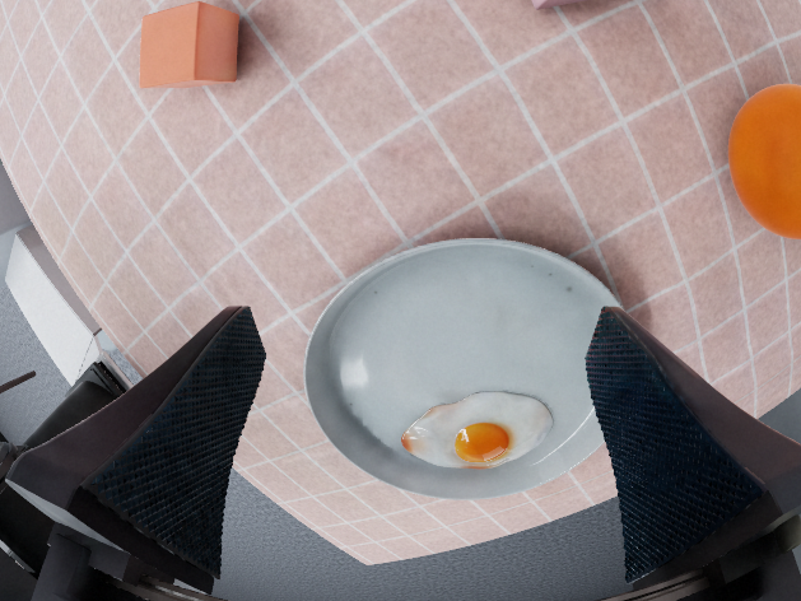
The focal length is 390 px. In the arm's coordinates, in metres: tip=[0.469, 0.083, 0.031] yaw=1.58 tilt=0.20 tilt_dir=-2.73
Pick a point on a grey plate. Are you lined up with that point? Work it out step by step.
Grey plate: at (498, 293)
Where the gripper would land: (436, 247)
Error right in the image ≈ 0.030 m
Error up in the image ≈ -0.027 m
Image right, in the arm's axes = (cos(yaw), sin(yaw)) = (cos(1.58), sin(1.58)) = (-0.009, 1.000)
Image up, in the arm's axes = (-sin(yaw), cos(yaw)) = (-1.000, -0.009)
Move = error right × image right + error up × image up = 0.030 × (-0.009, 1.000) + (-0.027) × (-1.000, -0.009) = (0.027, 0.030) m
Goal = tip + move = (0.469, 0.083) + (0.027, 0.030) = (0.496, 0.113) m
Length of the move = √(0.027² + 0.030²) = 0.040 m
Lined up (within 0.02 m)? 0.040 ≥ 0.02, so no
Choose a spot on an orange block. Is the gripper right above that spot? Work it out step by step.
Orange block: at (198, 37)
Where the gripper would land: (436, 247)
Error right in the image ≈ -0.096 m
Error up in the image ≈ 0.097 m
Image right, in the arm's axes = (cos(yaw), sin(yaw)) = (cos(1.58), sin(1.58)) = (-0.009, 1.000)
Image up, in the arm's axes = (-sin(yaw), cos(yaw)) = (-1.000, -0.009)
Move = error right × image right + error up × image up = -0.096 × (-0.009, 1.000) + 0.097 × (-1.000, -0.009) = (-0.096, -0.097) m
Goal = tip + move = (0.469, 0.083) + (-0.096, -0.097) = (0.373, -0.014) m
Length of the move = √((-0.096)² + (-0.097)²) = 0.136 m
Lined up (within 0.02 m)? 0.136 ≥ 0.02, so no
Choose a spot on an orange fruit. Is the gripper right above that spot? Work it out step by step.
Orange fruit: at (785, 159)
Where the gripper would land: (436, 247)
Error right in the image ≈ 0.146 m
Error up in the image ≈ 0.060 m
Image right, in the arm's axes = (cos(yaw), sin(yaw)) = (cos(1.58), sin(1.58)) = (-0.009, 1.000)
Image up, in the arm's axes = (-sin(yaw), cos(yaw)) = (-1.000, -0.009)
Move = error right × image right + error up × image up = 0.146 × (-0.009, 1.000) + 0.060 × (-1.000, -0.009) = (-0.061, 0.145) m
Goal = tip + move = (0.469, 0.083) + (-0.061, 0.145) = (0.408, 0.228) m
Length of the move = √((-0.061)² + 0.145²) = 0.157 m
Lined up (within 0.02 m)? 0.157 ≥ 0.02, so no
